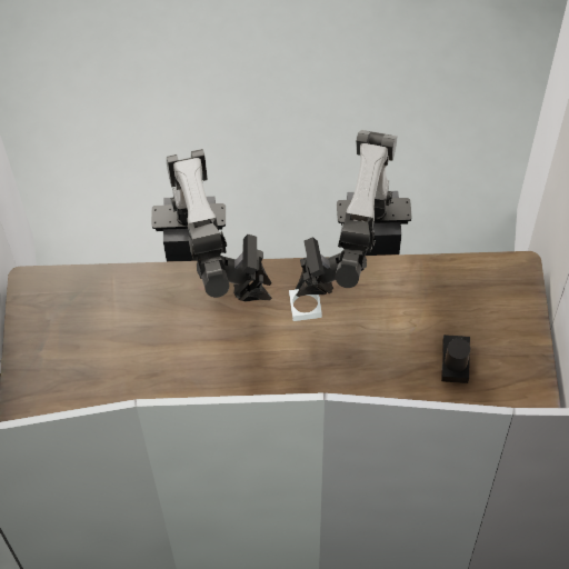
| sensor-to-spot at (167, 75) distance | 4.9 metres |
| nearer to lens (the spot at (365, 91) / the black peg at (456, 368)) | The black peg at (456, 368) |
| the spot at (91, 175) z-depth | 4.7 metres |
| distance camera to the spot at (490, 498) | 3.4 metres |
| depth gap the spot at (348, 49) vs the spot at (527, 381) | 1.4 metres |
| lens-to-spot at (500, 396) distance | 3.5 metres |
| the spot at (348, 49) to the black peg at (456, 368) straight line | 1.8 metres |
